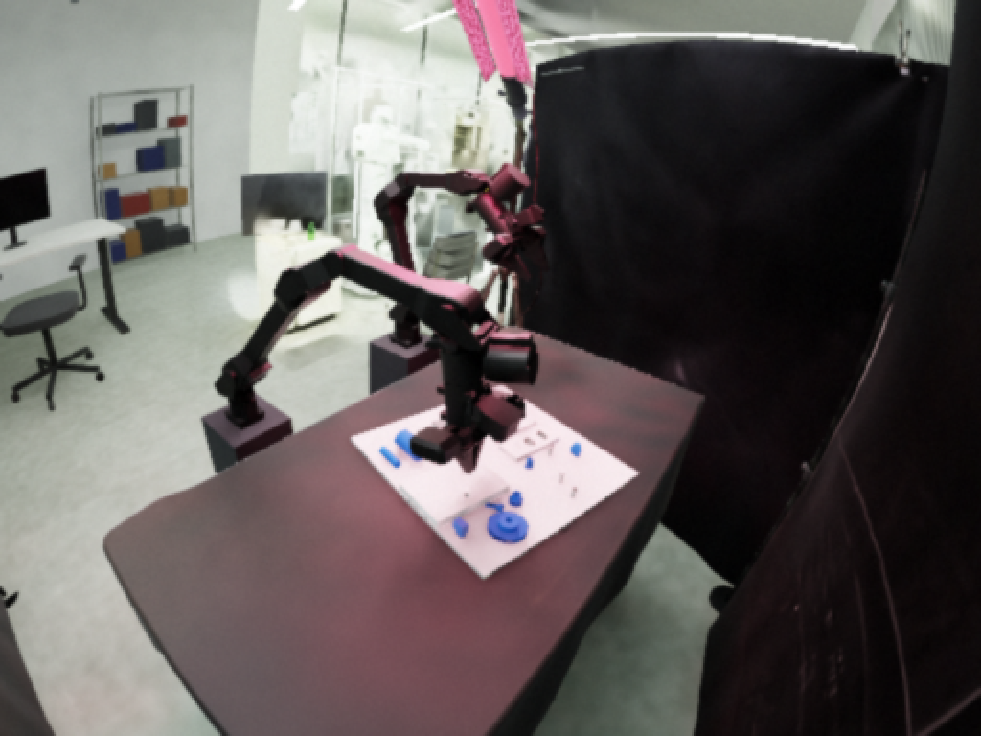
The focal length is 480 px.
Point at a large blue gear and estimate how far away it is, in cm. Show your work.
Position in the image: (497, 528)
Endpoints: (486, 528), (528, 528)
Apparent span = 528 - 486 = 42 px
Actual span ~ 6.3 cm
Depth = focal length * actual span / apparent span = 480 * 6.3 / 42 = 72.0 cm
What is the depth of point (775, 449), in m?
1.316
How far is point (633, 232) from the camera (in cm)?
174.6
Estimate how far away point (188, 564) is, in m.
0.554
